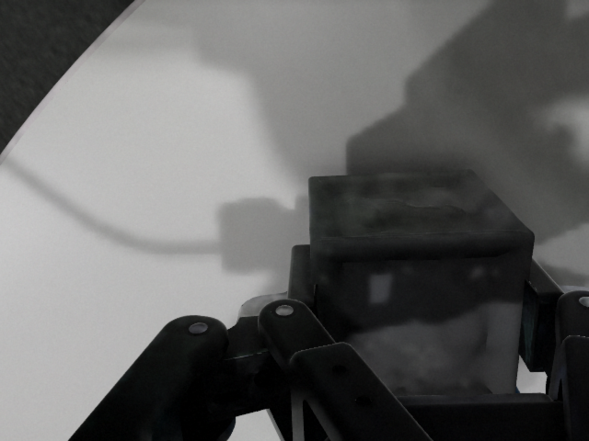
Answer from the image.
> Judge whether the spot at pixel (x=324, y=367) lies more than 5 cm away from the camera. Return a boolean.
True
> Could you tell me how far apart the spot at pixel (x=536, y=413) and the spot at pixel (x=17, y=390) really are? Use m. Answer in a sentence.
The 3D distance between the spot at pixel (x=536, y=413) and the spot at pixel (x=17, y=390) comes to 0.224 m.
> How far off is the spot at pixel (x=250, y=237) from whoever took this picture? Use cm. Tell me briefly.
The depth of the spot at pixel (x=250, y=237) is 21.5 cm.
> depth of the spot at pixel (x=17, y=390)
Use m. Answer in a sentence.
From the viewpoint of this photo, the spot at pixel (x=17, y=390) is 0.244 m away.
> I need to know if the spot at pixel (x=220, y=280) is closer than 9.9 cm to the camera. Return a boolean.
False
